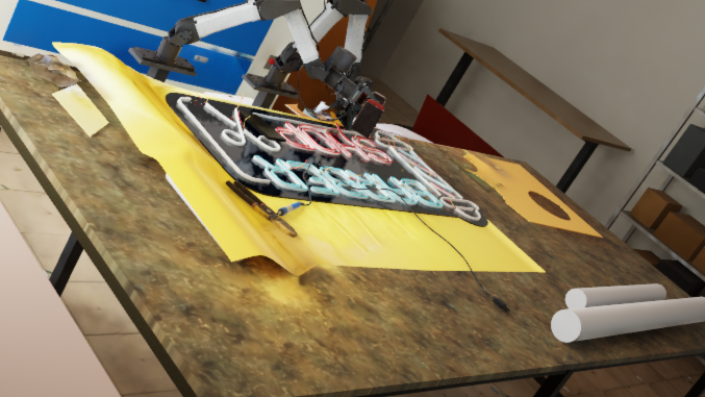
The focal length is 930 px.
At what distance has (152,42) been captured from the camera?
14.015 feet

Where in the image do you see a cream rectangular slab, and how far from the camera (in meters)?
[79, 109], 2.259 meters

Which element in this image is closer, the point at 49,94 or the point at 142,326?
the point at 142,326

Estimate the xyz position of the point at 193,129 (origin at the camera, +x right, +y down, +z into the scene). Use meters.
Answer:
(-0.433, -0.187, 2.515)

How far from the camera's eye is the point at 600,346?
2698 mm

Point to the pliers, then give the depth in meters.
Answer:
[240,192], 2.305 meters

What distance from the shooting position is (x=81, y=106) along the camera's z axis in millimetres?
2280

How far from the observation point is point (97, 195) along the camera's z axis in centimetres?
195.3

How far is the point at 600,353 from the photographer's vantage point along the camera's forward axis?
264.9cm

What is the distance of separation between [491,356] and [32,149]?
1168 millimetres

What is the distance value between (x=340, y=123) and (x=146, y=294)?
164.4 cm

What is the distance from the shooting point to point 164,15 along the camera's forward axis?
421.8 centimetres

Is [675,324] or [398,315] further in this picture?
[675,324]

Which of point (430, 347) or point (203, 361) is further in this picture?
point (430, 347)

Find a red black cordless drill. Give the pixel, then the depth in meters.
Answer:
(364,126), 2.897 meters

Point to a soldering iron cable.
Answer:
[500, 301]

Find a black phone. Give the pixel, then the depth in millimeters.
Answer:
(267, 127), 2786 millimeters

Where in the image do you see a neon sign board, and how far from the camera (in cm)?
(279, 167), 257.9 cm

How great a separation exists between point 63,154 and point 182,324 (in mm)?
562

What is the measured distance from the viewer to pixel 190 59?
14.612 feet

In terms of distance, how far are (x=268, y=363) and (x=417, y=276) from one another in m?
0.79

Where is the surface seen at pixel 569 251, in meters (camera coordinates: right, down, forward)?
(0.779, 0.191, 3.351)

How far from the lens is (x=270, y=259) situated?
210.4cm
